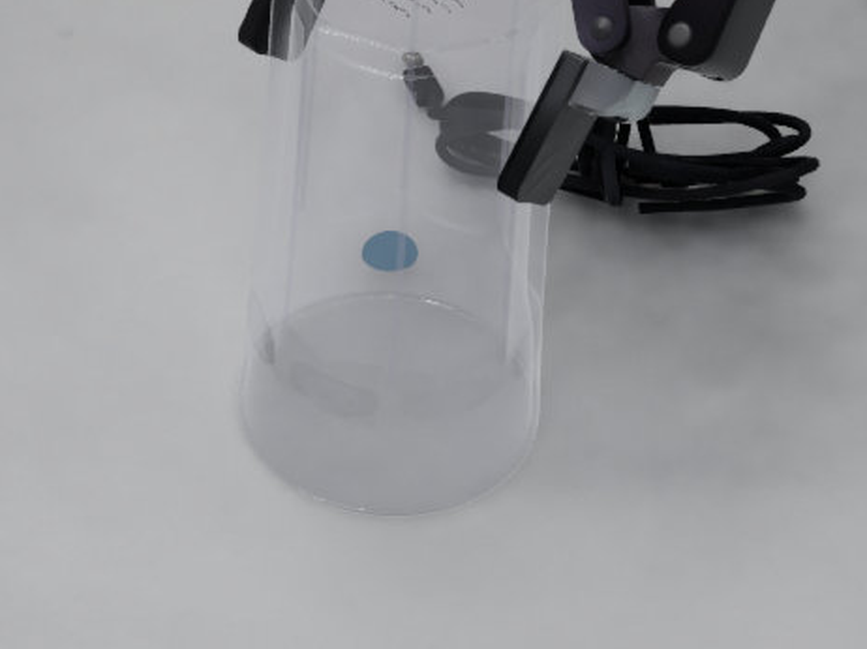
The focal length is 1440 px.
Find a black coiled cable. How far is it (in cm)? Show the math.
Position in the image: (595, 171)
Endpoints: (689, 106), (689, 211)
Size in pixels = 211 - 106 = 105 px
True size: about 3.8 cm
Depth = focal length * true size / size in pixels = 1440 * 3.8 / 105 = 52.1 cm
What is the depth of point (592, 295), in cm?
48.4
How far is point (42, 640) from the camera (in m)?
0.381
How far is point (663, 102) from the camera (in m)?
0.564
